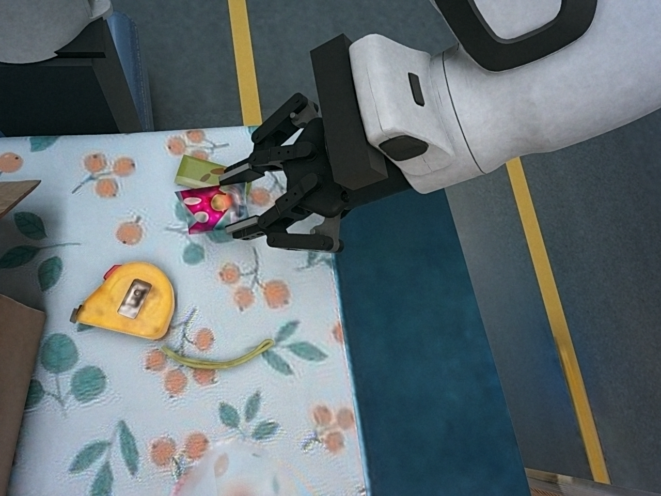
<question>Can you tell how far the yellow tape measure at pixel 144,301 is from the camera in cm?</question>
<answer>The camera is 43.3 cm from the yellow tape measure at pixel 144,301.</answer>
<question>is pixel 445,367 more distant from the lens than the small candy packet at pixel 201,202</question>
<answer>yes</answer>
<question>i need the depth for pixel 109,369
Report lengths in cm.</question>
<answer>It's roughly 44.4 cm from the lens.</answer>
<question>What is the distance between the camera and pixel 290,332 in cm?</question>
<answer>Depth: 48.6 cm.</answer>
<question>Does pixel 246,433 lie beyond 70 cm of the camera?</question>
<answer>no</answer>
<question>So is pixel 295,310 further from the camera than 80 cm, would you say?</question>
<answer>no</answer>
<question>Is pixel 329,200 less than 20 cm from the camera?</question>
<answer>no</answer>
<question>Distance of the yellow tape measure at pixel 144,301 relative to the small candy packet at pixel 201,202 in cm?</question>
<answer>It's about 10.4 cm.</answer>
